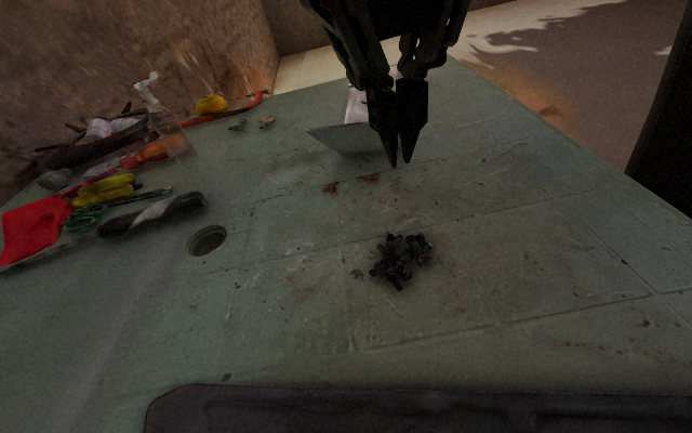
<question>Give me the depth of the point at (123, 417). Use a full sentence.</question>
<answer>The depth of the point at (123, 417) is 7.3 inches.</answer>
<question>Give me the depth of the clear bottle at (186, 146). Use a full sentence.</question>
<answer>The depth of the clear bottle at (186, 146) is 16.4 inches.</answer>
<question>Give me the depth of the dark oval ring at (83, 154). Use a full sentence.</question>
<answer>The depth of the dark oval ring at (83, 154) is 19.3 inches.</answer>
<question>Give me the depth of the orange handled screwdriver at (131, 159). Use a full sentence.</question>
<answer>The depth of the orange handled screwdriver at (131, 159) is 17.3 inches.</answer>
<question>Give me the depth of the red cloth at (25, 232). Use a full sentence.</question>
<answer>The depth of the red cloth at (25, 232) is 14.3 inches.</answer>
<question>Give me the depth of the point at (348, 349). Use a full sentence.</question>
<answer>The depth of the point at (348, 349) is 7.4 inches.</answer>
<question>Tell me the distance between the orange handled screwdriver at (131, 159) and the clear bottle at (186, 146). Use a full sentence.</question>
<answer>A straight line from the orange handled screwdriver at (131, 159) to the clear bottle at (186, 146) would be 4.0 inches long.</answer>
<question>Tell me the distance from the viewpoint to the orange curved band at (205, 118). Use a full sentence.</question>
<answer>The image puts the orange curved band at (205, 118) at a depth of 21.5 inches.</answer>
